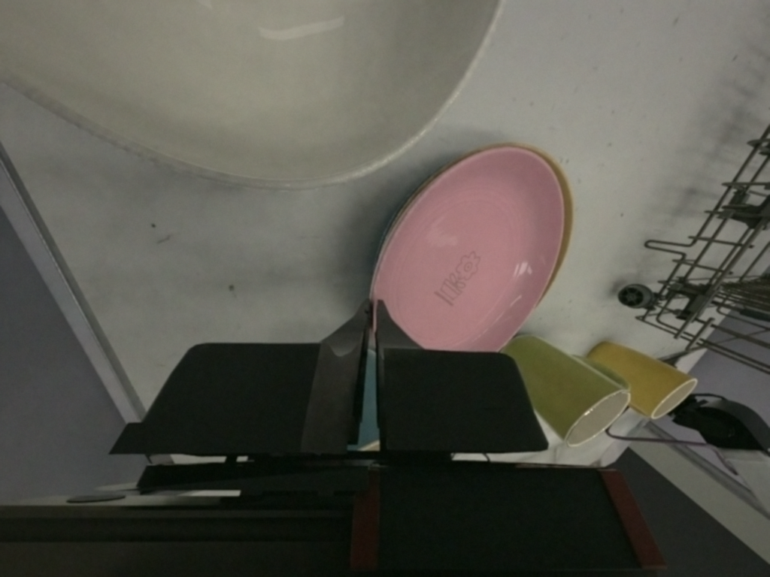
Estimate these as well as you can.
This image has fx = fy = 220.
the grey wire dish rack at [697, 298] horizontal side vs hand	Right
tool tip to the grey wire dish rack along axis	64 millimeters
